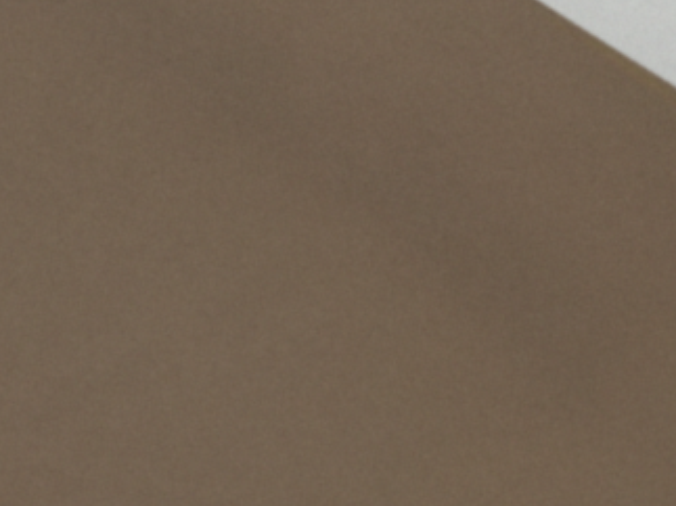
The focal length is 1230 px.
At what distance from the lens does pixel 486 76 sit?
444 mm

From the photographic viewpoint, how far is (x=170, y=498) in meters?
0.311

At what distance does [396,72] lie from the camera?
1.462 ft

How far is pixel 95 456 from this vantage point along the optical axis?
0.320 meters

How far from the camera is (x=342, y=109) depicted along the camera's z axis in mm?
429

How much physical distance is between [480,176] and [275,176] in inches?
2.65

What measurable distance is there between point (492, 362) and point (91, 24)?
0.712 feet

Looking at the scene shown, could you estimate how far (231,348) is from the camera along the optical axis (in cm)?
34.8

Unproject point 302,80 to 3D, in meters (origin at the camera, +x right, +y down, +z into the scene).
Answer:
(-0.013, -0.061, 0.441)

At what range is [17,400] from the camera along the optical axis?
0.334 metres

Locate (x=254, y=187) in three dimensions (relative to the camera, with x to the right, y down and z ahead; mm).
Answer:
(-27, -21, 399)

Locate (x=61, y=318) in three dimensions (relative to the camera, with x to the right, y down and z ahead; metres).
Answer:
(-0.080, 0.019, 0.356)

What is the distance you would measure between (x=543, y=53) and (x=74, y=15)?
0.580 ft

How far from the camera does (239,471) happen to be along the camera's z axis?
0.317 meters

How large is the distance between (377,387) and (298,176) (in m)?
0.093

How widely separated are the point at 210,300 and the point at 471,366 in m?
0.080

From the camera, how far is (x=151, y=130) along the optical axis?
0.420 metres

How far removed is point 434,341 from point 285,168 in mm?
89
